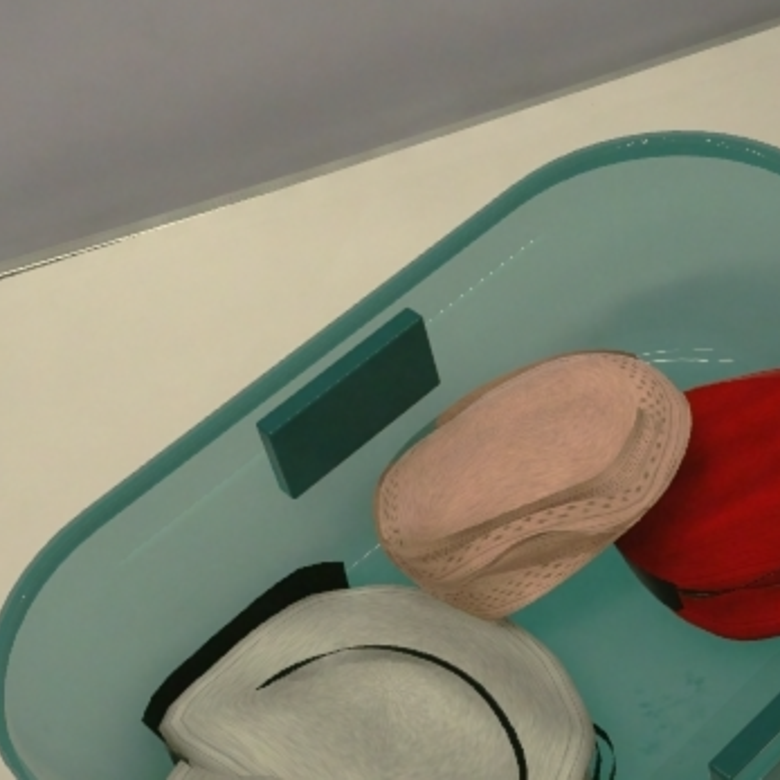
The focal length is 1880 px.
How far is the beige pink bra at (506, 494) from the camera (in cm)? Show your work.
True span ~ 11.8 cm
Edges: (407, 577), (658, 368)
Apparent span = sqrt((658 - 407)**2 + (577 - 368)**2) = 327 px
Depth = focal length * true span / apparent span = 1880 * 11.8 / 327 = 67.8 cm
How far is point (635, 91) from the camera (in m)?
0.907
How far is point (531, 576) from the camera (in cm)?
65.4
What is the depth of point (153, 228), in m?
0.932
